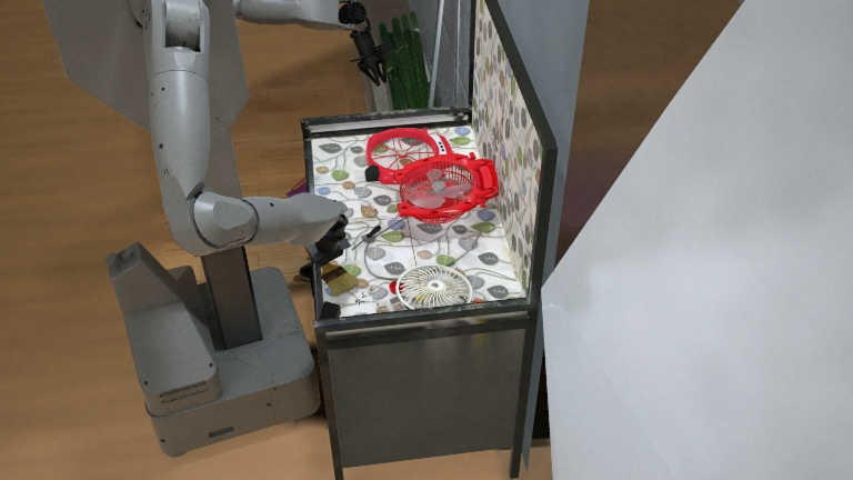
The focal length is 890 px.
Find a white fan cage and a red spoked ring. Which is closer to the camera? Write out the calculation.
White fan cage: pixel (435, 288), depth ≈ 219.9 cm
Red spoked ring: pixel (373, 168), depth ≈ 255.7 cm
Depths: 219.9 < 255.7
Closer: white fan cage
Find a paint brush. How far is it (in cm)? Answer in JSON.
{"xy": [330, 271], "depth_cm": 225.1}
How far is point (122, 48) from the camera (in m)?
1.934
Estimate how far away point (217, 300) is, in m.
2.559
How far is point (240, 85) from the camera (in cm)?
209.6
